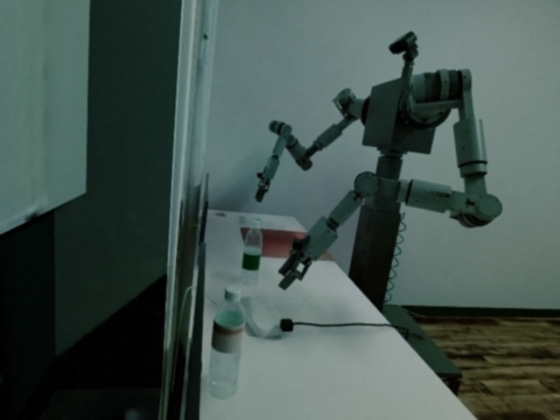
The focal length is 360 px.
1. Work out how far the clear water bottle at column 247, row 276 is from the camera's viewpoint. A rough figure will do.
It's roughly 122 cm from the lens.
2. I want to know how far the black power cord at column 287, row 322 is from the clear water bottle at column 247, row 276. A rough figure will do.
Best guess: 33 cm.
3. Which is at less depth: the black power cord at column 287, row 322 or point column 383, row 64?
The nearer one is the black power cord at column 287, row 322.
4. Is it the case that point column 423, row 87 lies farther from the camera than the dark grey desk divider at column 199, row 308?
yes
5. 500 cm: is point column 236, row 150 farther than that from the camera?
no
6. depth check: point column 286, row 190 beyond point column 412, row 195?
yes
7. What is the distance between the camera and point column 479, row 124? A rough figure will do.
Roughly 97 cm.
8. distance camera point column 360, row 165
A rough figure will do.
Looks like 253 cm.
